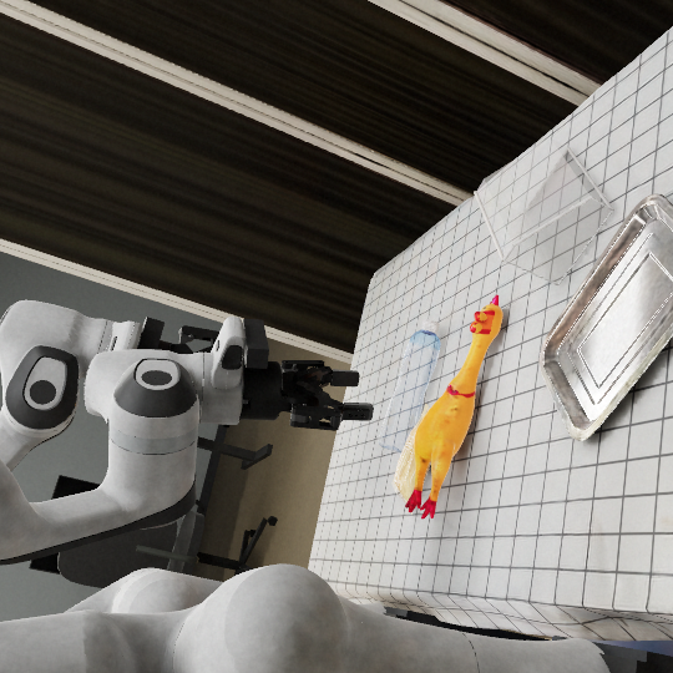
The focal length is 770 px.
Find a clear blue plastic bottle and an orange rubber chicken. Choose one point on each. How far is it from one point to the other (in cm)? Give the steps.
Clear blue plastic bottle: at (428, 340), depth: about 128.1 cm
Orange rubber chicken: at (434, 431), depth: about 110.2 cm
Gap in the image plane: about 13.5 cm
Depth gap = 128.1 - 110.2 = 17.9 cm
Distance = sqrt(gap in the image plane^2 + depth gap^2) = sqrt(13.5^2 + 17.9^2) = 22.4 cm
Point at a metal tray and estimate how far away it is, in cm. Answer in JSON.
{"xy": [664, 262], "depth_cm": 83.3}
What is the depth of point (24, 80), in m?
1.734
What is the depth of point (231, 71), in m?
1.760
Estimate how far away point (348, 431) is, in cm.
161.8
